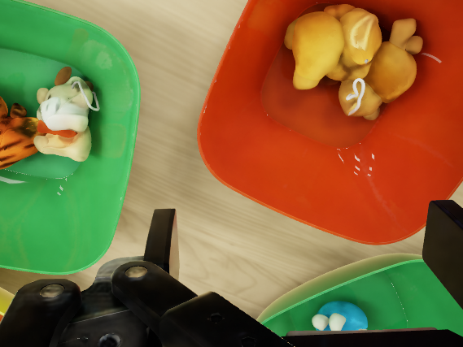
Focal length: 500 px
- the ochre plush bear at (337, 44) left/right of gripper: right
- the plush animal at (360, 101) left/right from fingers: 8.7 cm right
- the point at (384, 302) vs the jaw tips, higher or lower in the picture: lower
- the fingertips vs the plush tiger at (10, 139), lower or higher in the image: lower
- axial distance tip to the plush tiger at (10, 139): 23.1 cm
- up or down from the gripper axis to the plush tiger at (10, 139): down
